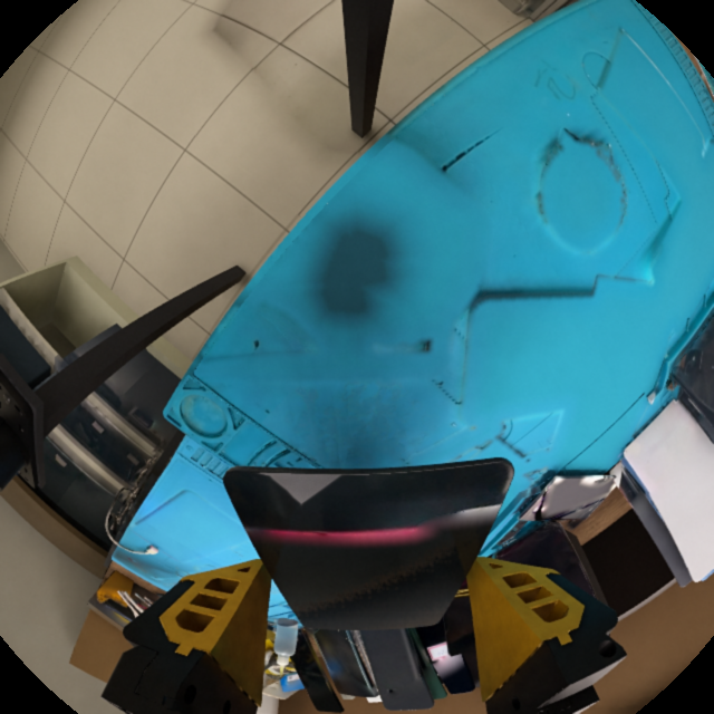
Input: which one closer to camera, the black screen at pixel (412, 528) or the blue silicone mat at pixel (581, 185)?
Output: black screen
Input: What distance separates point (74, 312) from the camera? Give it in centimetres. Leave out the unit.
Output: 94.6
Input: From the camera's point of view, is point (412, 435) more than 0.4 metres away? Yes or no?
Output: No
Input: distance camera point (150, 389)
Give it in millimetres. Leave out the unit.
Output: 924
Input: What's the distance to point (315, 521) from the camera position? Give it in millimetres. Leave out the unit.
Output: 82
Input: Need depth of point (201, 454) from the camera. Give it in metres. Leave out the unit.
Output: 0.192
